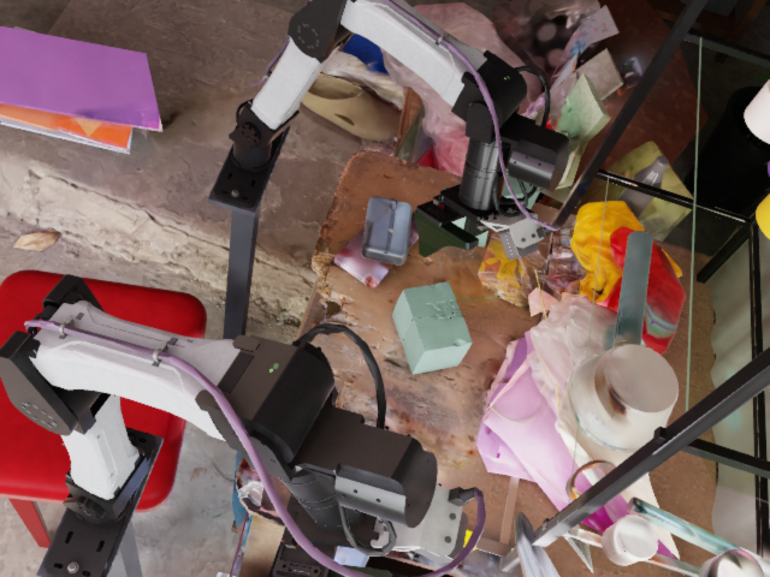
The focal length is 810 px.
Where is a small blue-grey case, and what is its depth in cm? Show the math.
Location: (389, 215)
Edge pixels: (364, 227), (410, 234)
Apparent size = √((410 - 364)² + (234 - 227)²) = 47 px
True size ≈ 7.5 cm
Depth = focal length × true size / apparent size = 810 × 7.5 / 47 = 129.3 cm
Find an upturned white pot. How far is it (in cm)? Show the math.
Location: (623, 388)
Edge pixels: (580, 429), (665, 360)
Apparent size = √((665 - 580)² + (429 - 360)²) = 109 px
True size ≈ 13.8 cm
Depth = focal length × true size / apparent size = 810 × 13.8 / 109 = 102.6 cm
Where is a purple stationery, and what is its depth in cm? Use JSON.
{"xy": [124, 91], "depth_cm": 197.4}
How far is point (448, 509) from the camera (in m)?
0.678
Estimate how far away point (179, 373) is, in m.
0.595
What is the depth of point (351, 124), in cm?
226.4
